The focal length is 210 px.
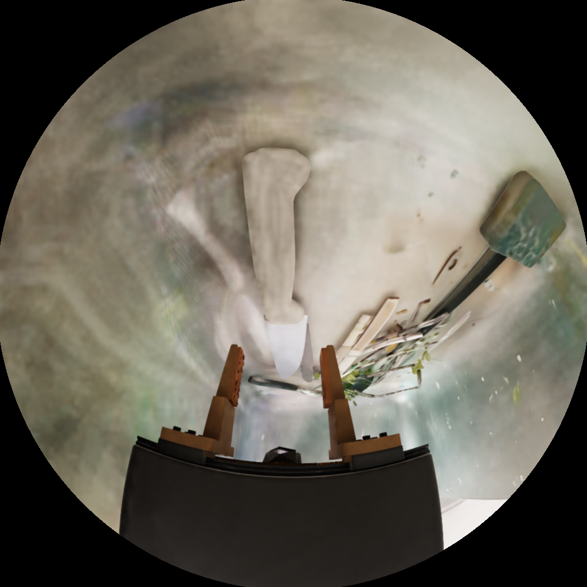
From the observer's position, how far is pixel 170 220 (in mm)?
100

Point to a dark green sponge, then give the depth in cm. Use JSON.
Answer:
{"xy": [508, 235], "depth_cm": 8.4}

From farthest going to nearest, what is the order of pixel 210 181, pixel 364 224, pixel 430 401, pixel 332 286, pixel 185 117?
1. pixel 430 401
2. pixel 332 286
3. pixel 364 224
4. pixel 210 181
5. pixel 185 117

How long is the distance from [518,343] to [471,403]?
0.128m

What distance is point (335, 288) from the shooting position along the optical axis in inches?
6.34

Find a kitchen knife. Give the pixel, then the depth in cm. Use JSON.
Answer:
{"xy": [266, 224], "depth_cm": 9.6}

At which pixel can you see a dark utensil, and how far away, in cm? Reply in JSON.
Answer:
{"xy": [460, 294], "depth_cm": 15.7}

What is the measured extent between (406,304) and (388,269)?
6.1cm

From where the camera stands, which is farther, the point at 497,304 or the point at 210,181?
the point at 497,304

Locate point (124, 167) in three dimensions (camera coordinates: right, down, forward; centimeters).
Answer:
(-8.0, -6.0, 6.0)

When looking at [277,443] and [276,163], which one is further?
[277,443]

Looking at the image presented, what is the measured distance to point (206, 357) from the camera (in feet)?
0.640

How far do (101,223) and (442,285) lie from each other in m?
0.255

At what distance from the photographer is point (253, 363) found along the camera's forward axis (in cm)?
26.0

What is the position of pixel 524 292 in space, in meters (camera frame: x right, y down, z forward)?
(0.272, -0.001, 0.130)

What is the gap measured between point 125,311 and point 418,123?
18.2cm

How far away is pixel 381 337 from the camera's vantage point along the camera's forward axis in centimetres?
21.1

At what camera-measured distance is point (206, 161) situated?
83mm

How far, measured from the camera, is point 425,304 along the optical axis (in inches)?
7.18

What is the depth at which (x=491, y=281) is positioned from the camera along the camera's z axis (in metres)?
0.151
